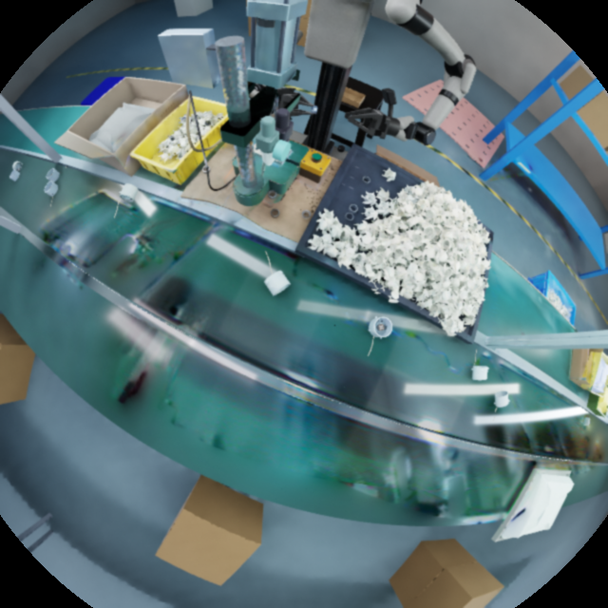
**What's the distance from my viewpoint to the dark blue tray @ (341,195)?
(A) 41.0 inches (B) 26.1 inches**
(B)

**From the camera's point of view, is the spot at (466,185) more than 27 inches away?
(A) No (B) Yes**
(B)

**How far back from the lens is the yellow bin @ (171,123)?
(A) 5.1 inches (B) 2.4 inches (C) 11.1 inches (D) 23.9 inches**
(D)

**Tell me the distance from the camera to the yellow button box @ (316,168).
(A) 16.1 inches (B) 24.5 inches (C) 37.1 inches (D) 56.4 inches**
(B)

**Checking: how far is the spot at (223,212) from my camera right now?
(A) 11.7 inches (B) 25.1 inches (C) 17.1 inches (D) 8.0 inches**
(B)

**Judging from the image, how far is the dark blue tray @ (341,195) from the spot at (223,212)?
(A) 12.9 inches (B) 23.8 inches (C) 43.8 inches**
(A)

